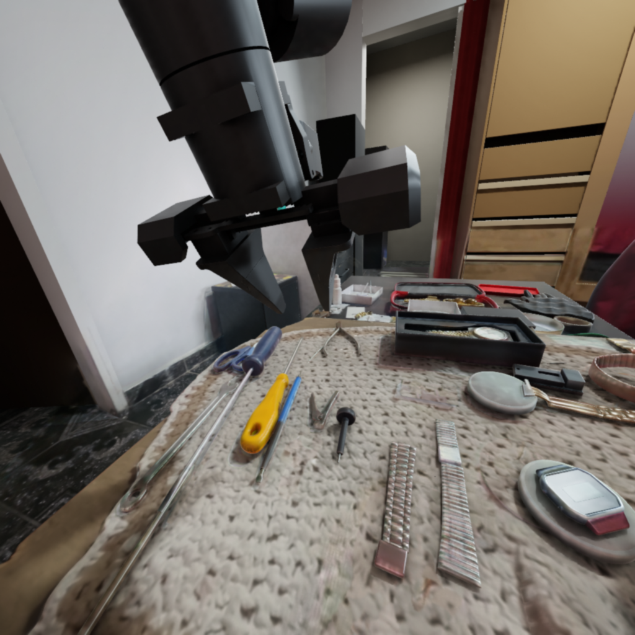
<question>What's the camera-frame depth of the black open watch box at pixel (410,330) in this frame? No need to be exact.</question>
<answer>Its depth is about 14 in.</answer>
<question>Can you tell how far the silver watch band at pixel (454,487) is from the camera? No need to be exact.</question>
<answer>7 in.</answer>
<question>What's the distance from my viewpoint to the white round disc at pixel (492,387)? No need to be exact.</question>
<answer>10 in or so.</answer>
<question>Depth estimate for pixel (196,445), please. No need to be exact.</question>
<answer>About 9 in from the camera.</answer>
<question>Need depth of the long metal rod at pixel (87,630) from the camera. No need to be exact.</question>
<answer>It's about 5 in away.</answer>
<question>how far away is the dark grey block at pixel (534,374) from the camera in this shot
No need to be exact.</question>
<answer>It's about 11 in away.</answer>
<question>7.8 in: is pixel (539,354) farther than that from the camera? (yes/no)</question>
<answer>yes</answer>
